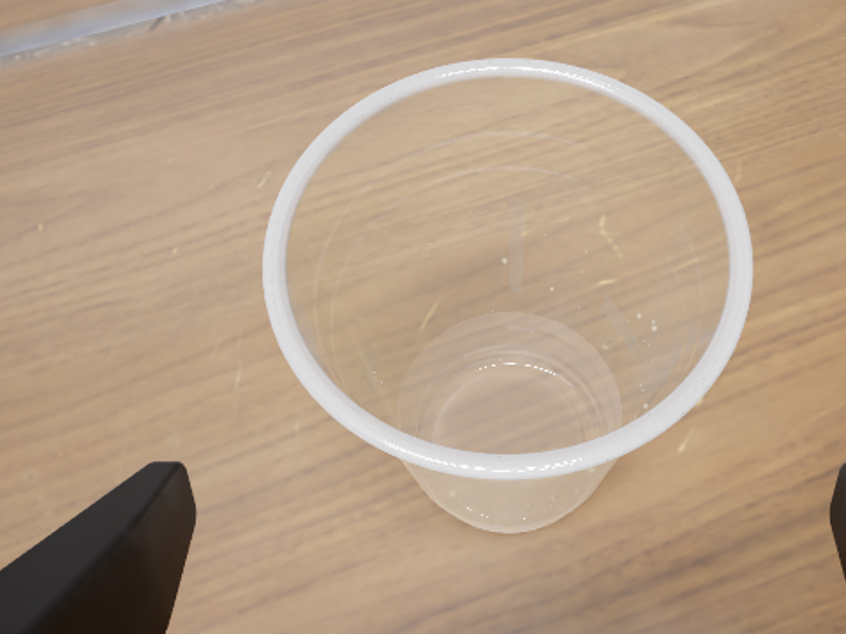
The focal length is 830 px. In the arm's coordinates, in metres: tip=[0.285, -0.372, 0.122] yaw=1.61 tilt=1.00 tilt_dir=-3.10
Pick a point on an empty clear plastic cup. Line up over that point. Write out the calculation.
Empty clear plastic cup: at (371, 219)
Spot straight below the gripper: (512, 626)
Error right in the image: about -0.034 m
Error up in the image: about 0.081 m
Image right, in the arm's axes = (cos(yaw), sin(yaw)) = (cos(1.61), sin(1.61)) = (-0.039, 0.999)
Image up, in the arm's axes = (-sin(yaw), cos(yaw)) = (-0.999, -0.039)
Move = error right * image right + error up * image up = -0.034 * (-0.039, 0.999) + 0.081 * (-0.999, -0.039) = (-0.080, -0.037) m
Target = tip + move = (0.285, -0.372) + (-0.080, -0.037) = (0.205, -0.409) m
Distance to move = sqrt((-0.080)^2 + (-0.037)^2) = 0.088 m
Lined up before the move (within 0.02 m)? 0.088 >= 0.02, so no
